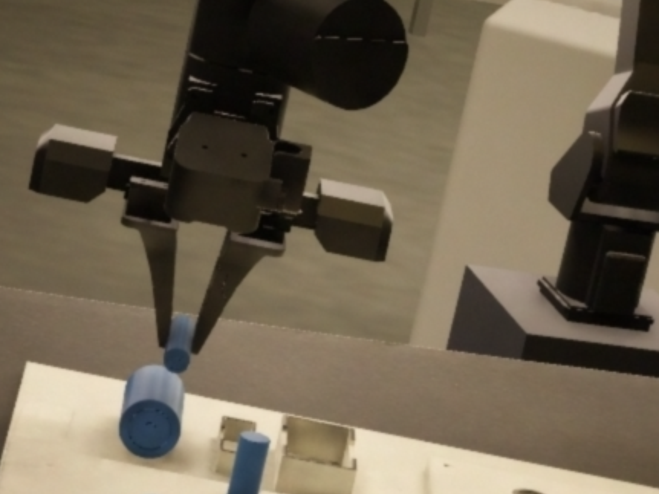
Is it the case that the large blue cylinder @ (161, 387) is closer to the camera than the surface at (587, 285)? Yes
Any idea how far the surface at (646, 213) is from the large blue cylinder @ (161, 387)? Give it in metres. Roughly 0.56 m
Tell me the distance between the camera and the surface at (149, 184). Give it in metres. Roughly 1.64 m
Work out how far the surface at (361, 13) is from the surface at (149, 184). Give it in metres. Roughly 0.16 m
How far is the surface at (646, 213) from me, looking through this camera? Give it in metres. Roughly 2.14 m
